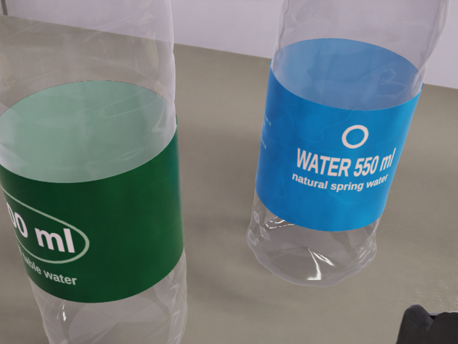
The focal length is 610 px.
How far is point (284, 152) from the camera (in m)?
0.27
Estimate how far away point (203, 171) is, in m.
0.39
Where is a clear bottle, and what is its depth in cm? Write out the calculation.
Position in the image: (323, 118)
Edge pixels: (262, 124), (403, 147)
Size in the image = sqrt((403 - 262)**2 + (147 - 124)**2) = 143 px
Physical size ~ 6.1 cm
Distance = focal length * physical size / size in the image = 610 * 6.1 / 143 = 26.0 cm
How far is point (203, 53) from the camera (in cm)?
50.8
